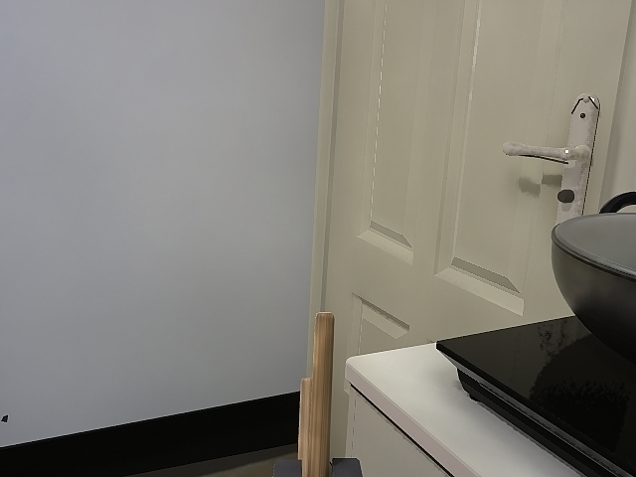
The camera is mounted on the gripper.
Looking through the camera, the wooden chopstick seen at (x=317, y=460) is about sixteen centimetres away.
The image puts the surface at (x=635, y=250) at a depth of forty-nine centimetres.
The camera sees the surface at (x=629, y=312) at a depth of forty-five centimetres.
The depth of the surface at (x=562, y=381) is fifty centimetres.
